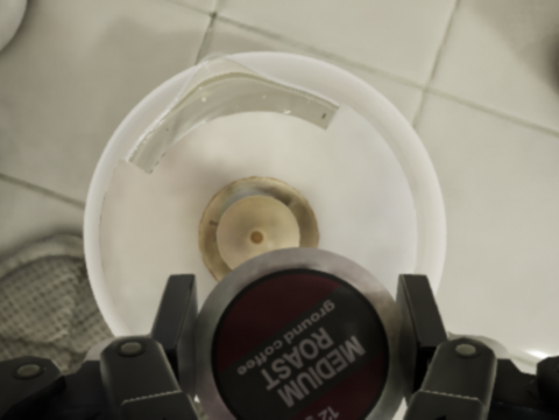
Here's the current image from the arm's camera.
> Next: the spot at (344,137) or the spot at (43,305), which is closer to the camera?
spot at (344,137)
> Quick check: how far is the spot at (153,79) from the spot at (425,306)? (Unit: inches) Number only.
10.6
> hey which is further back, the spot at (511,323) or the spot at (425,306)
spot at (511,323)
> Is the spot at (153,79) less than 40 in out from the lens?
Yes.
